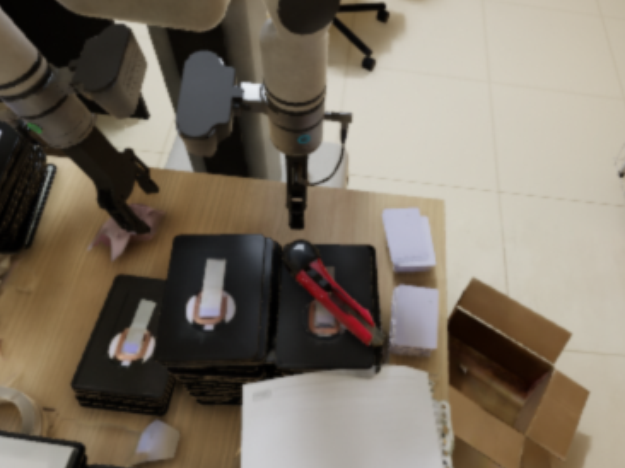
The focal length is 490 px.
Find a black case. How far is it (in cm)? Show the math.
Location: (219, 337)
Edge pixels: (164, 295), (261, 302)
Apparent size = √((261 − 164)² + (302 − 295)²) = 97 px
Physical size ≈ 10.1 cm
Depth = focal length × physical size / apparent size = 490 × 10.1 / 97 = 51.0 cm
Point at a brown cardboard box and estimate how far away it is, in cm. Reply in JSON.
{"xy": [497, 407], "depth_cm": 139.4}
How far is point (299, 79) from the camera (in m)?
0.414
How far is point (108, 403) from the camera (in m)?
0.566
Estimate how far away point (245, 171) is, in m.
1.066
